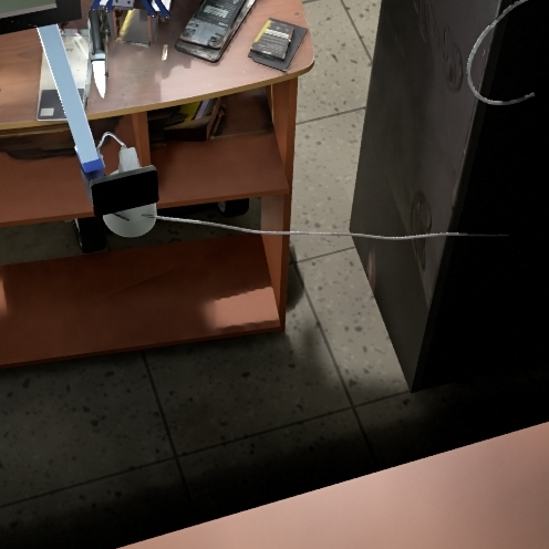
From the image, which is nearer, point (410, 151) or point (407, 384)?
point (410, 151)

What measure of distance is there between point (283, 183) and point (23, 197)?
409 mm

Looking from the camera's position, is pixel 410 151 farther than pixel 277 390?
No

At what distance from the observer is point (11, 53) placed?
6.683 feet

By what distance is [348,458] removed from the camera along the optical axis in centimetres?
253.3

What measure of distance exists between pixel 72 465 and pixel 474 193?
876 millimetres

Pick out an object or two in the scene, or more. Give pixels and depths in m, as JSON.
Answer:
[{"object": "tube light", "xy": [89, 164], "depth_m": 1.765}, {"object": "black phone", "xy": [209, 32], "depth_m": 2.048}]

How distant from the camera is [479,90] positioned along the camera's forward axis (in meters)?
1.941

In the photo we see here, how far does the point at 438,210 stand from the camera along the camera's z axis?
222.6cm

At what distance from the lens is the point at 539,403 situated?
2604mm

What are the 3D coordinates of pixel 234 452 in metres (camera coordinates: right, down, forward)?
(-0.071, 0.312, 2.535)

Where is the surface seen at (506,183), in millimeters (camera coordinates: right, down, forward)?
(346, -136, 2143)

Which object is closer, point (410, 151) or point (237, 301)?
point (410, 151)

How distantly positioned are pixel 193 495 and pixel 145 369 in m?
0.268

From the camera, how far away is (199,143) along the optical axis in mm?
2321

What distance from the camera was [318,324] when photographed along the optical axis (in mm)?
2689

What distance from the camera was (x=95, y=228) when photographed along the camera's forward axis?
104.17 inches

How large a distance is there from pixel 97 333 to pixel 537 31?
106.6cm
